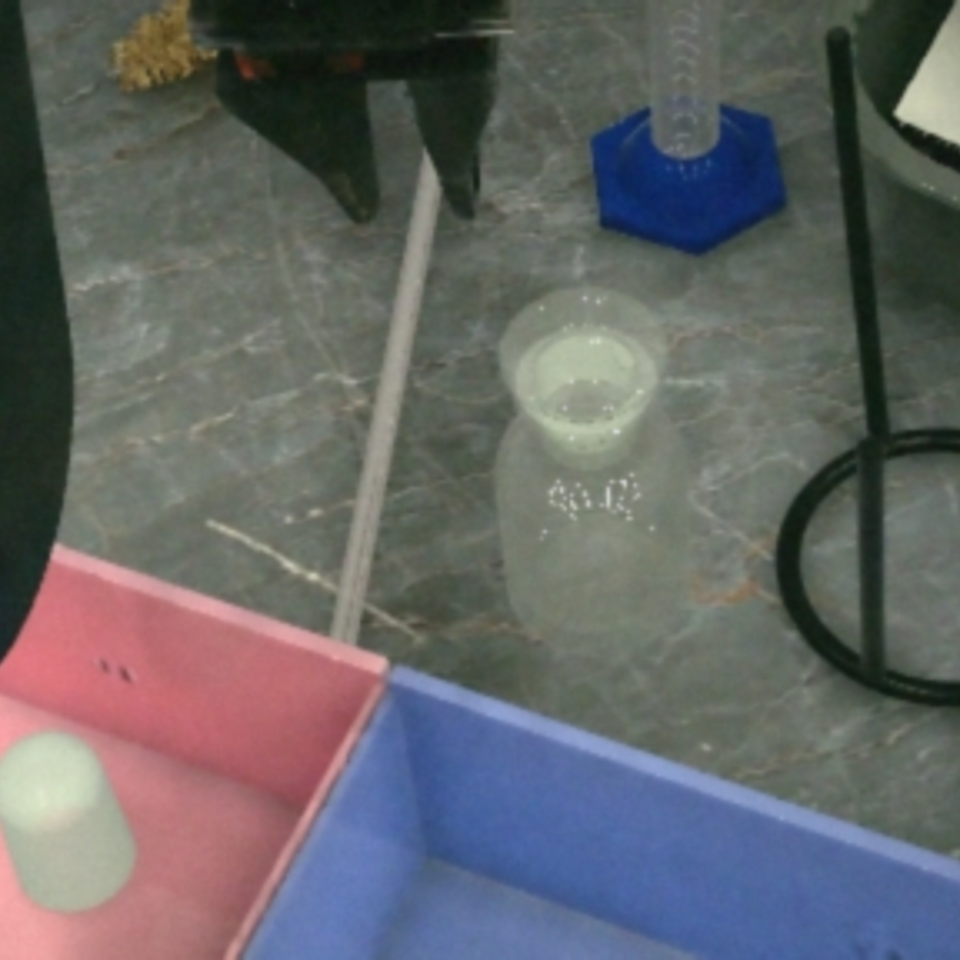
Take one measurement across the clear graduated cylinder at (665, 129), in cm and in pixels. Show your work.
True size ≈ 4.8 cm
Edges: (590, 140), (759, 116)
Apparent size = √((759 − 590)² + (140 − 116)²) = 171 px
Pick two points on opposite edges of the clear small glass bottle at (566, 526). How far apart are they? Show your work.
True size ≈ 4.5 cm
Edges: (500, 531), (689, 517)
Apparent size = √((689 − 500)² + (531 − 517)²) = 190 px
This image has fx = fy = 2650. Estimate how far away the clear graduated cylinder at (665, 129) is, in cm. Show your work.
Distance from the camera = focal length × true size / apparent size = 2650 × 4.8 / 171 = 74.4 cm
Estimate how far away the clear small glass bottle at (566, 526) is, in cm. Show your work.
Distance from the camera = focal length × true size / apparent size = 2650 × 4.5 / 190 = 62.8 cm
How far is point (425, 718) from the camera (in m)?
0.569
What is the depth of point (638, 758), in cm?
54.4
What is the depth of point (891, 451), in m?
0.670
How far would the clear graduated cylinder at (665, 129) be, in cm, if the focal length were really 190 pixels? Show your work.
Distance from the camera = focal length × true size / apparent size = 190 × 4.8 / 171 = 5.3 cm
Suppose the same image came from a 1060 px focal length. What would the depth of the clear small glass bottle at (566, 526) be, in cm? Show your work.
Distance from the camera = focal length × true size / apparent size = 1060 × 4.5 / 190 = 25.1 cm
